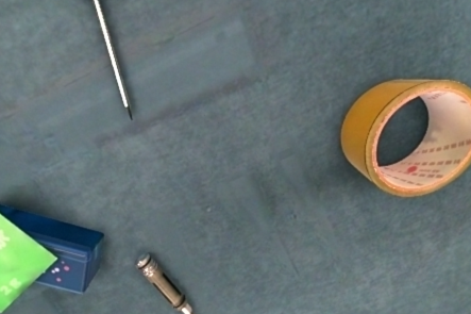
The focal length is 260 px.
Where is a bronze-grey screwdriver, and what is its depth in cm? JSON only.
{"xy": [169, 295], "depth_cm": 28.9}
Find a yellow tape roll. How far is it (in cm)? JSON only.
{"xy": [441, 159], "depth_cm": 22.3}
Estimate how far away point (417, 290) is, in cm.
31.4
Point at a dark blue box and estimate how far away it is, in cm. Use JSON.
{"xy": [88, 240], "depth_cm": 26.1}
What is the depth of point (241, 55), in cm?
22.1
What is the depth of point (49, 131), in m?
0.241
